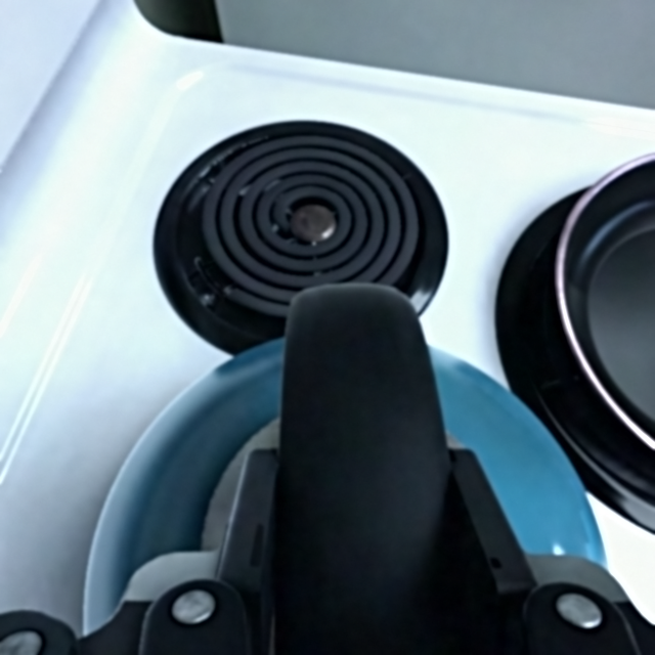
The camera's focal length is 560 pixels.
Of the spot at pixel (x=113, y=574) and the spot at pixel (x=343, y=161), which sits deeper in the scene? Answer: spot at pixel (x=343, y=161)
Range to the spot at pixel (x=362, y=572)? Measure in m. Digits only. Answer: 0.089
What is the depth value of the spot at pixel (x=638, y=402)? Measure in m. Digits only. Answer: 0.307
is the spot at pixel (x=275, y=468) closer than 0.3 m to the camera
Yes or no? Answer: Yes.
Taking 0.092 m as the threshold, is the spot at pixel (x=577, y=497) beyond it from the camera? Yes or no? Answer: Yes.
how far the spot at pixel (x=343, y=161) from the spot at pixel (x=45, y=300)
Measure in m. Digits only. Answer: 0.211
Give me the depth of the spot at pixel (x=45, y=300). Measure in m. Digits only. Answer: 0.340
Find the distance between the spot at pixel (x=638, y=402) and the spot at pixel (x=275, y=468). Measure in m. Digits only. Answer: 0.274
